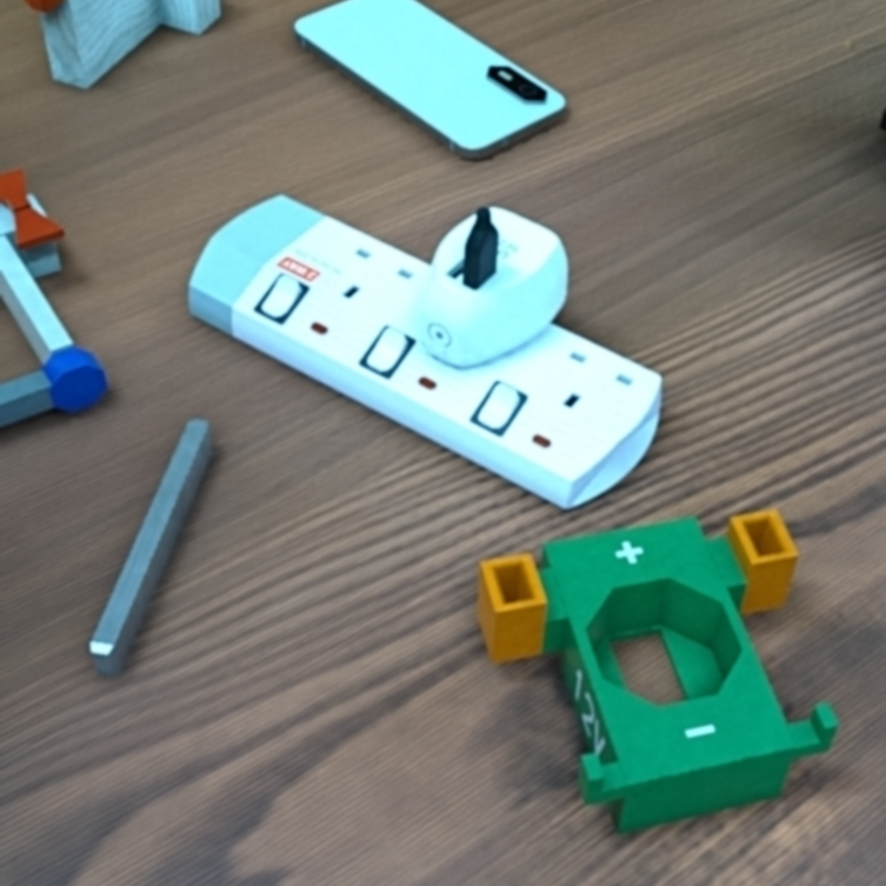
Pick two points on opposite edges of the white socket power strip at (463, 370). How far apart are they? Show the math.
Real size ~ 20.9 cm
Opposite edges: (205, 247), (641, 456)
Size in pixels = sqrt((641 - 205)**2 + (456 - 247)**2) = 484 px
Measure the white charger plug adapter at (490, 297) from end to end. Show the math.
Real size ~ 6.8 cm
Opposite edges: (460, 365), (526, 220)
Size in pixels = sqrt((526 - 460)**2 + (365 - 220)**2) = 159 px
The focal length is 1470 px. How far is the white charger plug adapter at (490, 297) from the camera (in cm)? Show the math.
Distance = focal length * real size / size in pixels = 1470 * 6.8 / 159 = 62.9 cm
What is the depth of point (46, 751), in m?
0.486
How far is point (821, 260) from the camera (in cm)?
70.0
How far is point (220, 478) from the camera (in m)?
0.573
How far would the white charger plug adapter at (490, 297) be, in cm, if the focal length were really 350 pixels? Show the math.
Distance = focal length * real size / size in pixels = 350 * 6.8 / 159 = 15.0 cm
